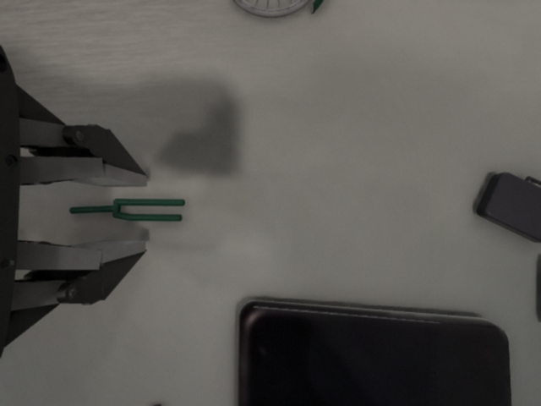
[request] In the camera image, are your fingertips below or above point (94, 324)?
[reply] above
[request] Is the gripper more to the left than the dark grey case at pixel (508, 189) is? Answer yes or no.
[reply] yes
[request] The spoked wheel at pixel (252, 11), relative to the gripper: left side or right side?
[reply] right
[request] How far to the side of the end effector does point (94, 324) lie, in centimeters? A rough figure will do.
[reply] 3 centimeters left
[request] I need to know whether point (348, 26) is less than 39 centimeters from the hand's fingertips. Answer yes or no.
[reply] yes
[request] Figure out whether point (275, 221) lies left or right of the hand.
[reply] right
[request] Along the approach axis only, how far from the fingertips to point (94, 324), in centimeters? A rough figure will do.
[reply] roughly 2 centimeters
